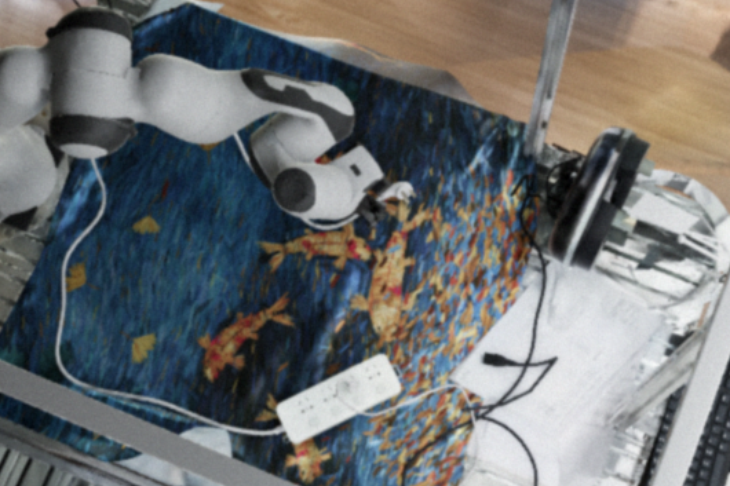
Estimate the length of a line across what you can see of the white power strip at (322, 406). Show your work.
Physical size ≈ 23.5 cm
Edges: (274, 431), (398, 369)
Apparent size = √((398 − 274)² + (431 − 369)²) = 139 px
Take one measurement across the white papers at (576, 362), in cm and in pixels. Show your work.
Physical size ≈ 33.8 cm
Edges: (534, 461), (612, 279)
Apparent size = √((612 − 534)² + (461 − 279)²) = 198 px
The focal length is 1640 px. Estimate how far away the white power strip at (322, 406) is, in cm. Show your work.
Distance from the camera = focal length × physical size ÷ apparent size = 1640 × 23.5 ÷ 139 = 277.3 cm
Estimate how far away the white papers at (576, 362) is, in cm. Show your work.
Distance from the camera = focal length × physical size ÷ apparent size = 1640 × 33.8 ÷ 198 = 280.0 cm
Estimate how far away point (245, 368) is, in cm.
280.9
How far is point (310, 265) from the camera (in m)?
2.85
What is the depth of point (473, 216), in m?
2.87
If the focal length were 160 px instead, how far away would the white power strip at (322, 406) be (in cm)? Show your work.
Distance from the camera = focal length × physical size ÷ apparent size = 160 × 23.5 ÷ 139 = 27.1 cm
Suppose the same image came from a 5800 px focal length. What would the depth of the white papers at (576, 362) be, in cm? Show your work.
Distance from the camera = focal length × physical size ÷ apparent size = 5800 × 33.8 ÷ 198 = 990.1 cm
